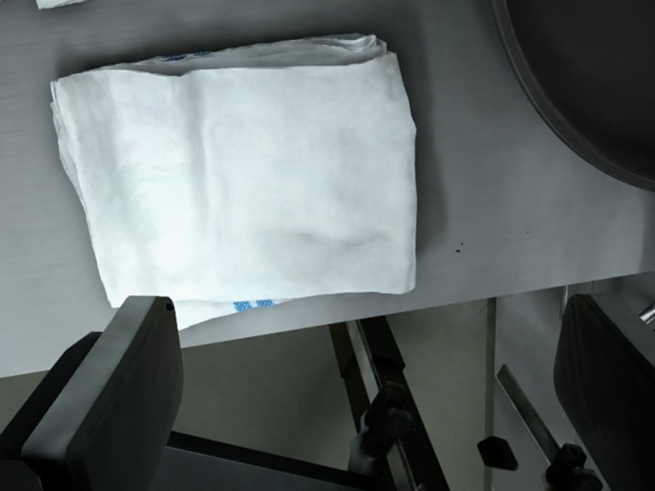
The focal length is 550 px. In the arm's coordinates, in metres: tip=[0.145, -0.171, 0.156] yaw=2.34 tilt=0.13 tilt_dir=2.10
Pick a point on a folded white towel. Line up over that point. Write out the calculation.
Folded white towel: pixel (293, 142)
Where the gripper would land: (295, 104)
Offset right in the picture ≈ 0.000 m
Offset up in the picture ≈ -0.021 m
Picture right, in the arm's axes = (cos(yaw), sin(yaw)) = (cos(2.34), sin(2.34)) = (-0.696, 0.718)
Picture up, in the arm's axes = (-sin(yaw), cos(yaw)) = (-0.718, -0.696)
Move = offset right × picture right + offset up × picture up = 0.000 × (-0.696, 0.718) + (-0.021) × (-0.718, -0.696) = (0.015, 0.015) m
New position = tip + move = (0.145, -0.171) + (0.015, 0.015) = (0.160, -0.156) m
Distance to move = √(0.015² + 0.015²) = 0.021 m
Lined up before the move (within 0.02 m)? 0.021 ≥ 0.02, so no
